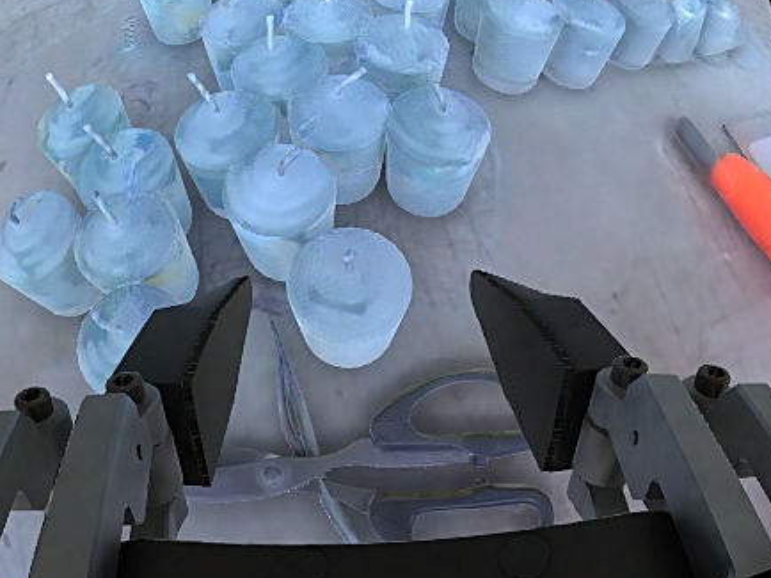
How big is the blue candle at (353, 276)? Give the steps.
Physical size: about 4.5 cm
Edge pixels: (315, 353), (375, 233)
Size in the image = sqrt((375 - 315)^2 + (353 - 233)^2) = 134 px
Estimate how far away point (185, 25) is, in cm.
24.6
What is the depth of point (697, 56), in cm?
25.9
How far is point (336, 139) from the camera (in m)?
0.181
